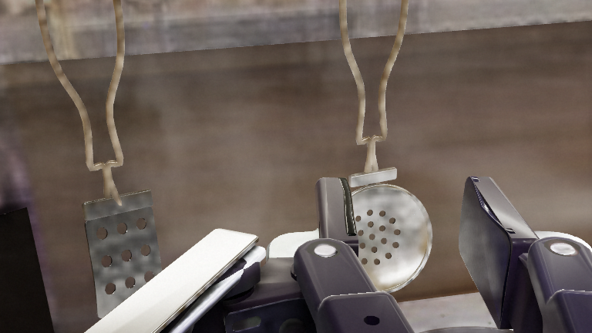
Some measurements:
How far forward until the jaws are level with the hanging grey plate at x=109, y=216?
5.7 centimetres
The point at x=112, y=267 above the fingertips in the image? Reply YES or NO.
NO
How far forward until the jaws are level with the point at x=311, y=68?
12.7 centimetres
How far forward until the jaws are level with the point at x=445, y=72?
13.6 centimetres
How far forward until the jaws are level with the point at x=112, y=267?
5.0 centimetres
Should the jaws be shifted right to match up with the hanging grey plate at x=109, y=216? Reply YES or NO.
NO
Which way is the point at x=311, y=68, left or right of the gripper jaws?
left
